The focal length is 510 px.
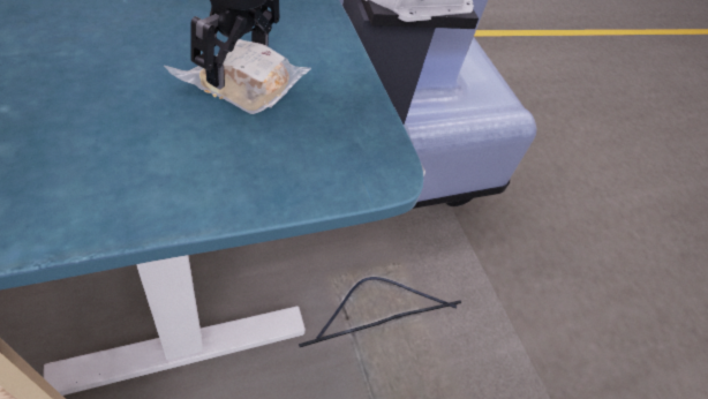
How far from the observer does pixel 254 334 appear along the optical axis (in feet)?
4.11

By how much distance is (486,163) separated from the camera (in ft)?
4.53

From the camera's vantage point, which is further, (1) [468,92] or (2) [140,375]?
(1) [468,92]

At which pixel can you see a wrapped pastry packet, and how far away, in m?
(256,64), 0.671 m

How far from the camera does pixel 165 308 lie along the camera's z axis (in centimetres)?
100.1

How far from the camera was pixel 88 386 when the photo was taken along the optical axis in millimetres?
1142

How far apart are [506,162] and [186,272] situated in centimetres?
91.0

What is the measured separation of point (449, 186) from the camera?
1415 mm

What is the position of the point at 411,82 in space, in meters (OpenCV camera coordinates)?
(0.118, -0.238, 1.024)

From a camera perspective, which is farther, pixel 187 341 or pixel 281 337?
pixel 281 337

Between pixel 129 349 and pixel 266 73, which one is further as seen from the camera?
pixel 129 349

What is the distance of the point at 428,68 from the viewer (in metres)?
1.28

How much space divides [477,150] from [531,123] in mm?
171

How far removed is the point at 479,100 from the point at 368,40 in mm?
554

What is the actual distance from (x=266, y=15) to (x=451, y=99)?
0.76m

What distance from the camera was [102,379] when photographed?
3.744 feet

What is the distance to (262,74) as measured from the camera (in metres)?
0.67

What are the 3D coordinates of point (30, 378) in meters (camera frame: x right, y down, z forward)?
(-0.366, 0.204, 0.606)
